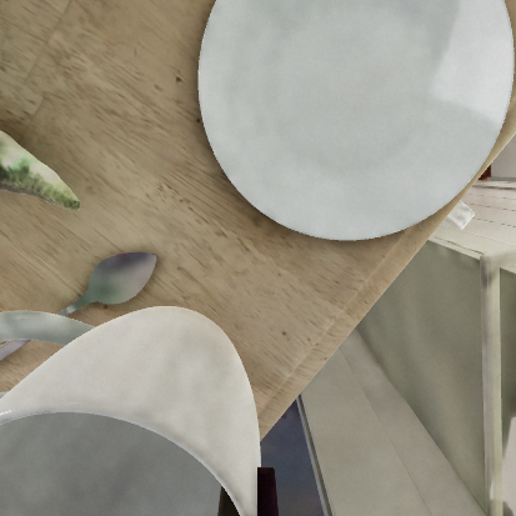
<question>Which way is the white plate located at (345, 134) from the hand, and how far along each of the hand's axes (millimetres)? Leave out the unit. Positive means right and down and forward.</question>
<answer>56, -122, 126</answer>
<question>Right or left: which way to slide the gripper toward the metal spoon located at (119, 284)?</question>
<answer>left</answer>
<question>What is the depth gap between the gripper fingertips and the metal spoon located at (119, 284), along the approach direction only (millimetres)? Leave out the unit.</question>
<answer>126</answer>
